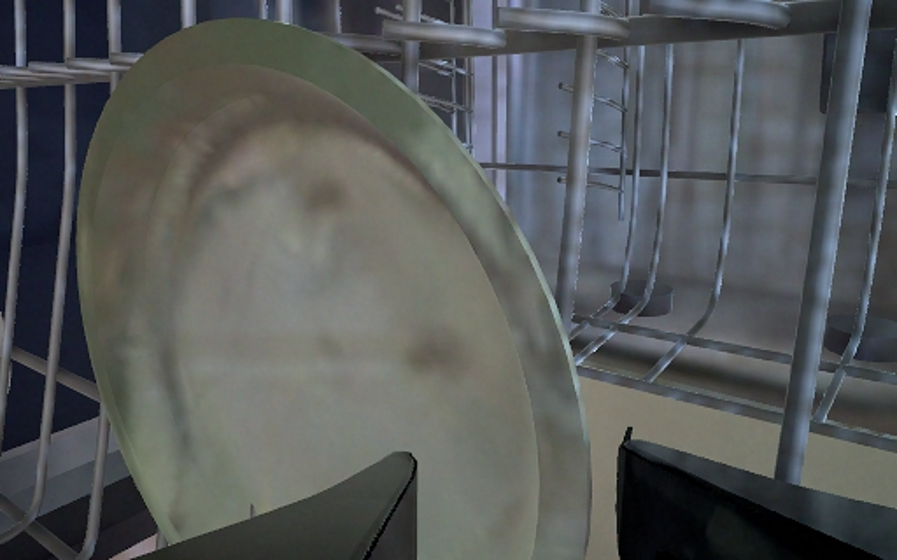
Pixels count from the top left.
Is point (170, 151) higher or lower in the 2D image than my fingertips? Higher.
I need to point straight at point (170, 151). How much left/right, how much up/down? Left: 67mm, up: 45mm.
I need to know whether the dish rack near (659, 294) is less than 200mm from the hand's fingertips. No.
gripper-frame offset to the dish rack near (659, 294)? Right: 110mm, down: 52mm, forward: 285mm.
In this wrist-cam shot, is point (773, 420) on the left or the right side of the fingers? Right.
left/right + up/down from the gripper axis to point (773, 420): Right: 115mm, down: 65mm.
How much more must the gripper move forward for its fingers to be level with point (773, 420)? Roughly 153mm.
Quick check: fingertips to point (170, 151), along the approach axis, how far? Roughly 54mm.
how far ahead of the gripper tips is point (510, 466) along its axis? Roughly 9mm.
